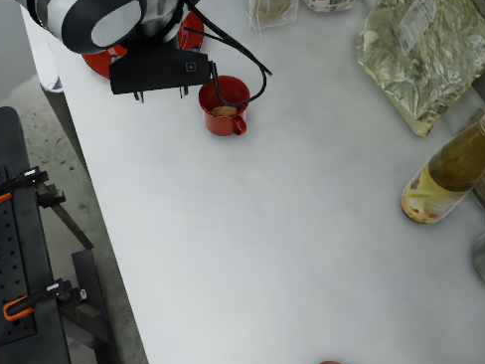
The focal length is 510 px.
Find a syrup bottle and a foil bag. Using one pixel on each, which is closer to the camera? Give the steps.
Syrup bottle: at (460, 169), depth ≈ 70.5 cm
Foil bag: at (419, 23), depth ≈ 86.3 cm
Compare the depths: 70.5 < 86.3
Closer to the camera: syrup bottle
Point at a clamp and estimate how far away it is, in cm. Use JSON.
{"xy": [52, 198], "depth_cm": 94.3}
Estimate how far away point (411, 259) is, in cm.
84.5
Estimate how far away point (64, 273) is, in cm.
179.7
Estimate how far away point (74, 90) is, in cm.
102.0
